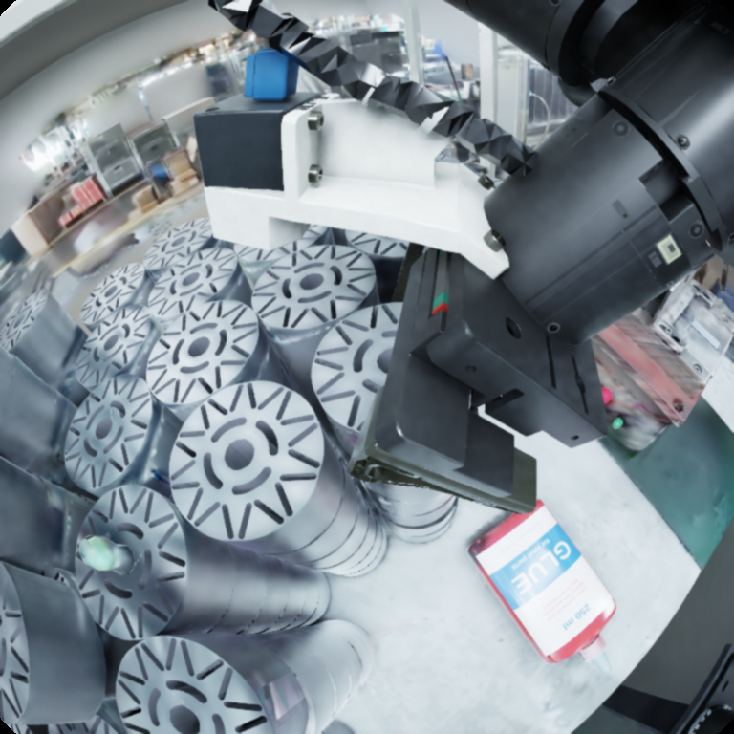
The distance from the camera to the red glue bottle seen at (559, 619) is 216 mm.
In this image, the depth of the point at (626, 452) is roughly 321 mm.
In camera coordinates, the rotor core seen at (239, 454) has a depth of 150 mm.
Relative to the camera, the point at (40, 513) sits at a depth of 114 mm.
